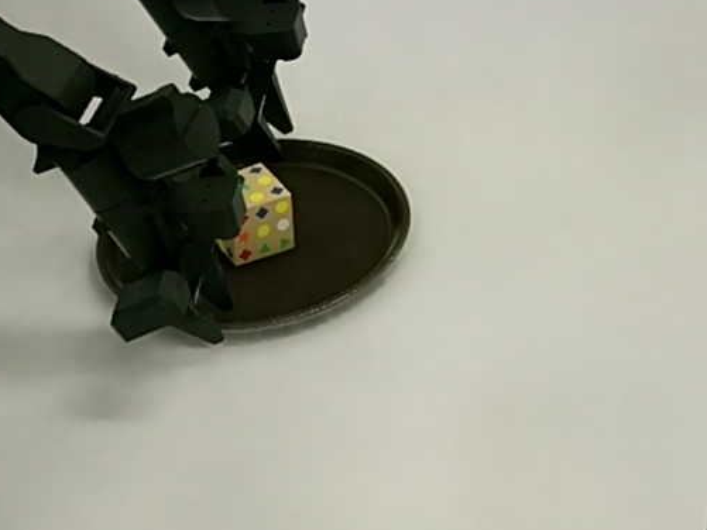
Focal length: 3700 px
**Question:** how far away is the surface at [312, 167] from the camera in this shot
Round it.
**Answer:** Roughly 3.3 m.

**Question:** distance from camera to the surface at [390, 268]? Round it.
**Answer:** Roughly 3.1 m.

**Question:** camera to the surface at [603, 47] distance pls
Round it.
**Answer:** Roughly 3.4 m.

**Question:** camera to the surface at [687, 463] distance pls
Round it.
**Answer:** Roughly 2.9 m.

